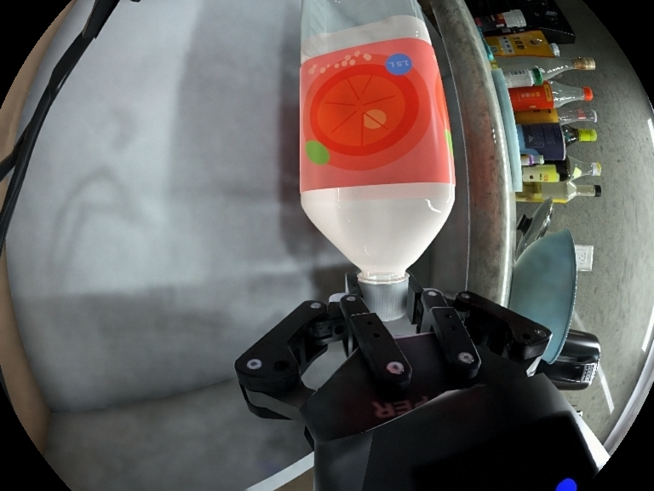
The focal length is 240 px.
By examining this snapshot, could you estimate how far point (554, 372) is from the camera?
0.780 ft

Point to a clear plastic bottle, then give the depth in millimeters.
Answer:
(375, 194), 108 millimeters

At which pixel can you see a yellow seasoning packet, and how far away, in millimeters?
[516, 48], 296 millimeters

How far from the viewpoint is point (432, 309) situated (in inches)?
3.93

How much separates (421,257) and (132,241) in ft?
1.061

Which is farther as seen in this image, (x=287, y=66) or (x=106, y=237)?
(x=287, y=66)

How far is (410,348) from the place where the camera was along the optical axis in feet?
0.279

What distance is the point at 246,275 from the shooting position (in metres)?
0.141

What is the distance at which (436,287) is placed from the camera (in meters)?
0.348

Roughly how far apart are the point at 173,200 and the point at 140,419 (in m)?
0.118

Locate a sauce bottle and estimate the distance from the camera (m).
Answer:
(524, 99), 0.346 m

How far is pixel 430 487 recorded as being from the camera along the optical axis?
0.021 m

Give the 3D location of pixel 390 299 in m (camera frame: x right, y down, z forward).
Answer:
(0.036, 0.031, 0.135)

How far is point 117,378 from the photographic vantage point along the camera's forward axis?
8.1cm

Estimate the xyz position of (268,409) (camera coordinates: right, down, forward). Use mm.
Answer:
(-22, 61, 75)

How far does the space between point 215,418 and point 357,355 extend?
8.3 centimetres

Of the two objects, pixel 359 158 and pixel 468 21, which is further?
pixel 468 21

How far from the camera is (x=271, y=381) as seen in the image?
7.1 cm

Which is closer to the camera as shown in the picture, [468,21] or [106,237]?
[106,237]

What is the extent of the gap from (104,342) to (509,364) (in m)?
0.181
